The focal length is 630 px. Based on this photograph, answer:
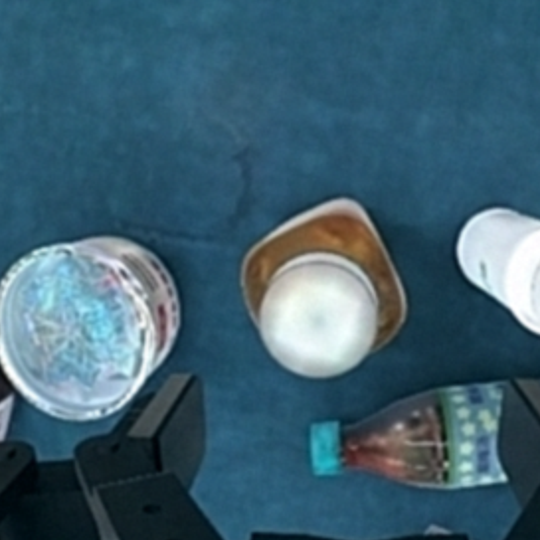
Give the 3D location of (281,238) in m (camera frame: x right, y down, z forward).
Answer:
(0.005, -0.012, 0.241)

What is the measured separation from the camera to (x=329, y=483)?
0.405 metres

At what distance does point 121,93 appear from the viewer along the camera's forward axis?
38.3 cm

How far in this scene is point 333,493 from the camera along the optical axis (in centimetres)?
40.6

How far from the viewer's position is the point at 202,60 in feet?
1.226

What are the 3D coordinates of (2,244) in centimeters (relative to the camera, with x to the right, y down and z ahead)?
(-18.6, -1.8, 40.8)

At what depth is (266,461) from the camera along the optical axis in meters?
0.408

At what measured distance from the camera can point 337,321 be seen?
0.203 m

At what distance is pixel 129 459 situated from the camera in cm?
10.2

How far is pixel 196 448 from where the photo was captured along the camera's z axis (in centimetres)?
14.2

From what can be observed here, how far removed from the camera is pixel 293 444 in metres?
0.404

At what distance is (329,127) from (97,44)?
16.1 centimetres

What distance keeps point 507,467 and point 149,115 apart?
31.7 cm

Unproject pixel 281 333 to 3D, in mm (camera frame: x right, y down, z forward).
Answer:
(4, 21, 206)
